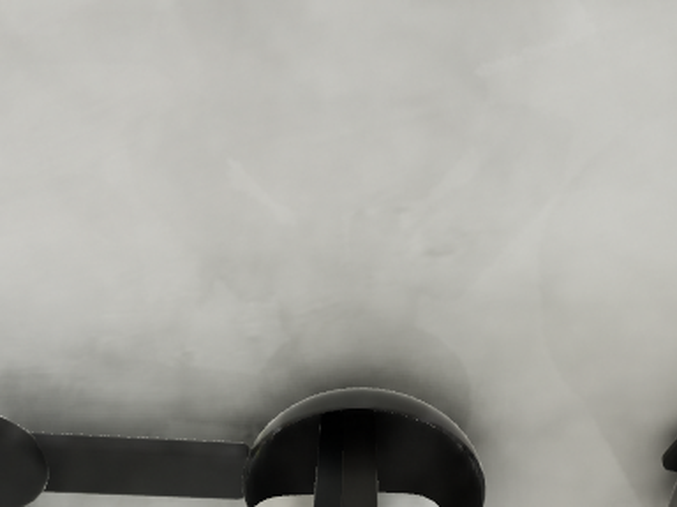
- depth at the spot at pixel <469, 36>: 6 in
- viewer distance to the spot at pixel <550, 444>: 8 in
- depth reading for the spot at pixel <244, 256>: 7 in
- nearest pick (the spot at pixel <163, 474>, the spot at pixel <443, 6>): the spot at pixel <443, 6>
